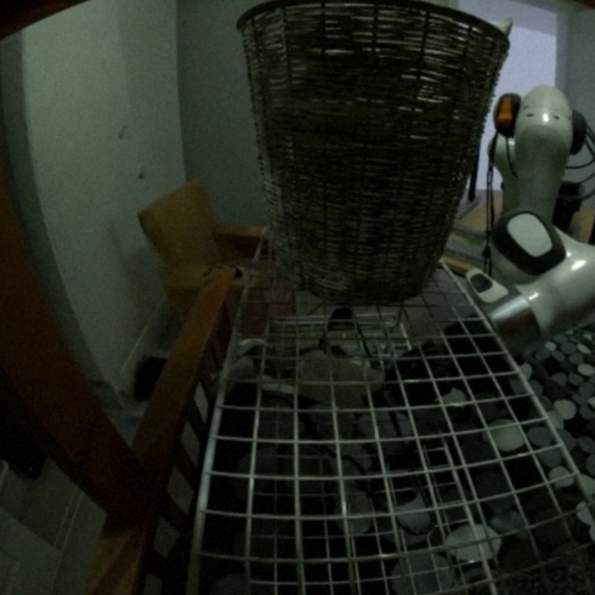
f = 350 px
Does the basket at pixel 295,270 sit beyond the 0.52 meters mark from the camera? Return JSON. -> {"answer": false}
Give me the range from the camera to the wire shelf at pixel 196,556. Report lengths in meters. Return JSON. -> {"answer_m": 0.152}
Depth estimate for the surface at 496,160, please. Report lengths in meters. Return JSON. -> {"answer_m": 0.860}
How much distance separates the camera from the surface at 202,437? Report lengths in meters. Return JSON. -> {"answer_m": 0.638}
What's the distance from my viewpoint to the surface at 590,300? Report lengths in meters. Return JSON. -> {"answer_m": 0.310}
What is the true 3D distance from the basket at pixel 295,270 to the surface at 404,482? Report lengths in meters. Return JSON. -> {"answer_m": 0.414}
